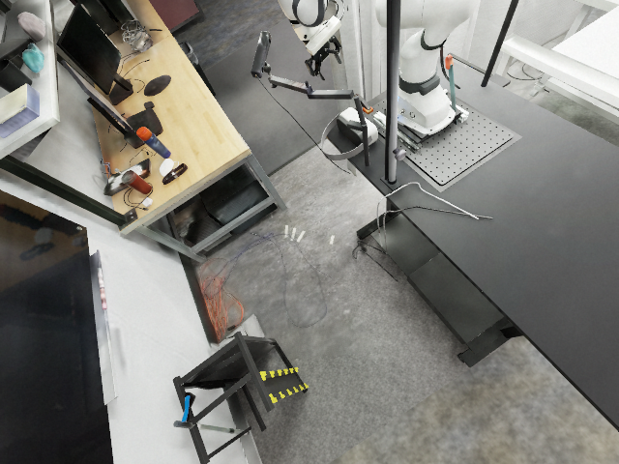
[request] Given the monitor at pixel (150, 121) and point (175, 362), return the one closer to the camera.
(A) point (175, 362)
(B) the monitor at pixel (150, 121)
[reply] A
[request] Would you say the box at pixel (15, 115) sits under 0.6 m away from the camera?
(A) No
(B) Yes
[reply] A
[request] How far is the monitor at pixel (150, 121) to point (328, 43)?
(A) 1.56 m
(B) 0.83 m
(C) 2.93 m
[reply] A
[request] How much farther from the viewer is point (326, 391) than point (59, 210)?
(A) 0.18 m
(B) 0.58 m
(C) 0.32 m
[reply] C
